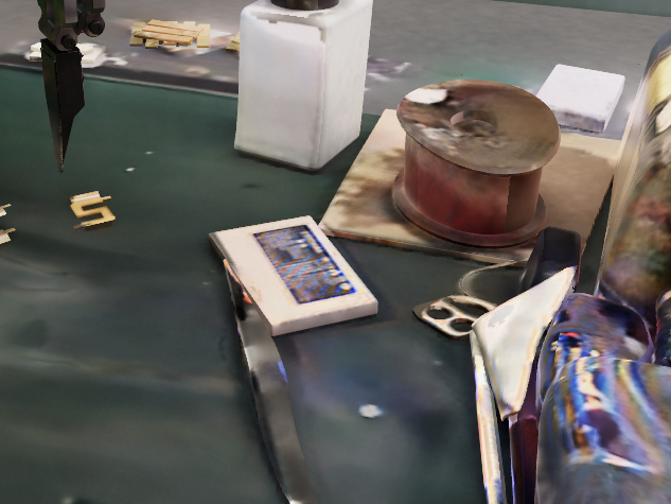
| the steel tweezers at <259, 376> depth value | 35.6 cm |
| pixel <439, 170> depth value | 43.4 cm |
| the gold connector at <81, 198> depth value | 47.0 cm |
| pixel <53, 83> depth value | 43.5 cm |
